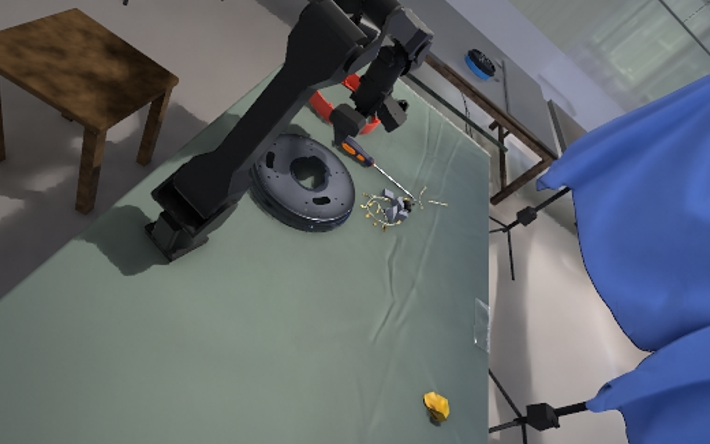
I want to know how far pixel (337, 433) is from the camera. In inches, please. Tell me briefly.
Depth: 22.6 inches.

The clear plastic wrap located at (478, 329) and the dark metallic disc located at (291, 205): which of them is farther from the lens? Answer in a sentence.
That would be the clear plastic wrap.

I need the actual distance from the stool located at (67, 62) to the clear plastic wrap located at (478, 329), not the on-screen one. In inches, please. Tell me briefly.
Just about 49.6 inches.

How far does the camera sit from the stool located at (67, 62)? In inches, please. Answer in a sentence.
It's 41.5 inches away.

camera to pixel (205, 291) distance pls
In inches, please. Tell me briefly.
Looks like 22.9 inches.

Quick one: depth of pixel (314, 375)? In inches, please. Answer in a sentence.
The depth is 23.7 inches.

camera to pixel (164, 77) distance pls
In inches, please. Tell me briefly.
47.4 inches, roughly.

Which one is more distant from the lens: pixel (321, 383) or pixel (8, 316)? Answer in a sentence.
Pixel (321, 383) is the farther one.

